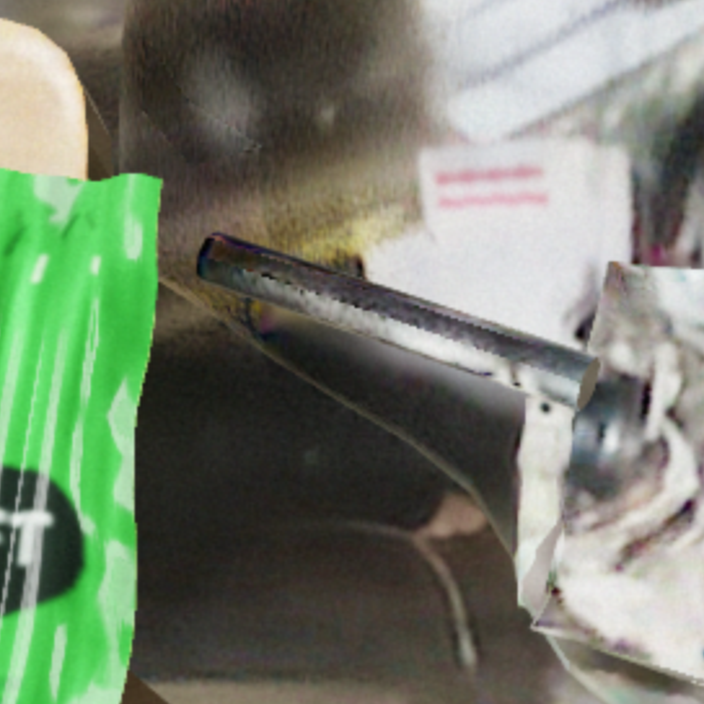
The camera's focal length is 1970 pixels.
[request] At what distance from the camera does pixel (627, 591) appear?
[reply] About 868mm from the camera.
[request] Estimate the true distance between pixel (666, 353) and pixel (663, 565).
[reply] About 110mm apart.
[request] How far is pixel (6, 324) from where the picture was taken?
[reply] Estimated at 321mm.
[request] Pixel (130, 223) is how far from the camera?
[reply] Estimated at 326mm.
[request] How far does the camera sit from pixel (666, 353)?
[reply] Depth: 929mm.
[request] Would you say pixel (138, 265) sits under 660mm away from the camera? Answer yes or no.
[reply] Yes.
[request] Let me know the depth of pixel (19, 500).
[reply] Close to 310mm.
[request] Guess how far pixel (663, 565) is from the lens.
[reply] Looks like 871mm.
